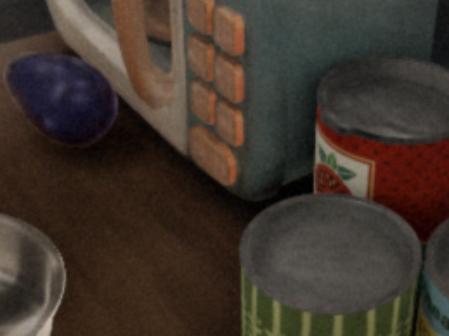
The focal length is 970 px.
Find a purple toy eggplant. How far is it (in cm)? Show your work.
Location: (45, 84)
Edge pixels: (31, 122), (90, 64)
Size in the image = sqrt((90 - 31)^2 + (122 - 64)^2) = 83 px
True size: about 3.8 cm
Distance from the camera = focal length * true size / size in the image = 970 * 3.8 / 83 = 44.4 cm
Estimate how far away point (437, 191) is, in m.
0.37
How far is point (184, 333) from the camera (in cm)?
37.5
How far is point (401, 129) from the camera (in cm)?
37.4
